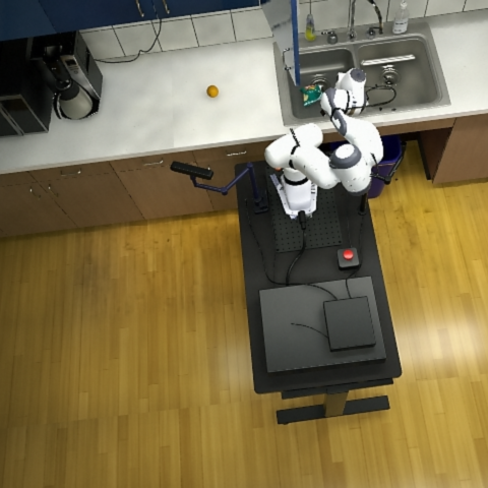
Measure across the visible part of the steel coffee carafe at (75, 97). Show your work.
Actual size: about 19.8 cm
Edges: (52, 99), (90, 97)
Apparent size = sqrt((90 - 52)^2 + (99 - 97)^2) = 38 px
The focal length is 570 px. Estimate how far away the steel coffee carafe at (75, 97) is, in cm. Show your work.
Distance = focal length * actual size / apparent size = 570 * 19.8 / 38 = 297.0 cm
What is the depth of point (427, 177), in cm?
358.3
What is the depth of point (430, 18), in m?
3.027
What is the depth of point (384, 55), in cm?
306.7
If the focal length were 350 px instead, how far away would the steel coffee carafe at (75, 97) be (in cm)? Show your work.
Distance = focal length * actual size / apparent size = 350 * 19.8 / 38 = 182.4 cm
